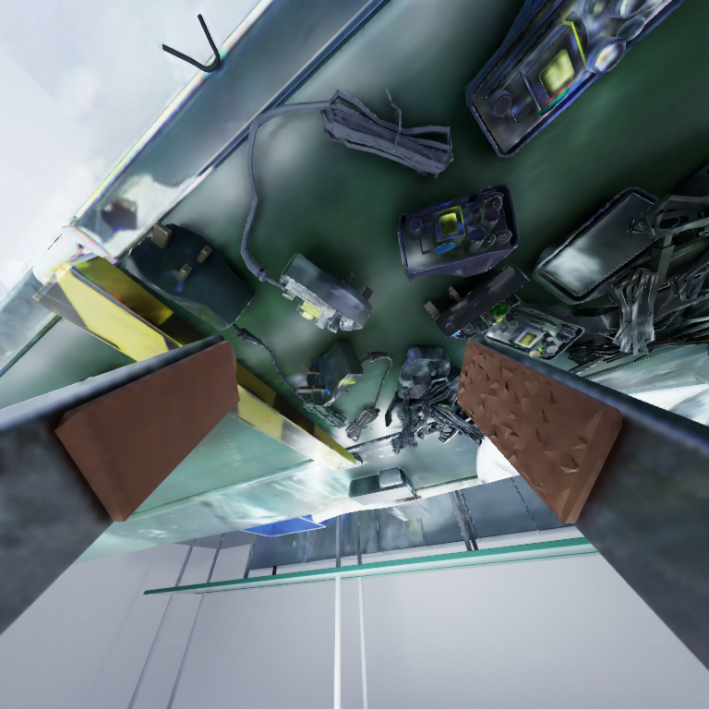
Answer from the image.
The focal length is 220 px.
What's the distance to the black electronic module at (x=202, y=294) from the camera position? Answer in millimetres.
166
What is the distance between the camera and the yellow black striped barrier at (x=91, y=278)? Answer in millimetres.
165
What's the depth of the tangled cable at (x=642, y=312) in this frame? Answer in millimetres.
178
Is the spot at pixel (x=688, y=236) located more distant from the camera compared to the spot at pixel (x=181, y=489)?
No.
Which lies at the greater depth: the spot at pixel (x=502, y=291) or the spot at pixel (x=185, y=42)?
spot at pixel (x=502, y=291)
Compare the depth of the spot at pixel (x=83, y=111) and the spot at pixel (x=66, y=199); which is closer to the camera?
spot at pixel (x=83, y=111)
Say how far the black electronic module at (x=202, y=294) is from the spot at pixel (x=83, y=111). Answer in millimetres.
108
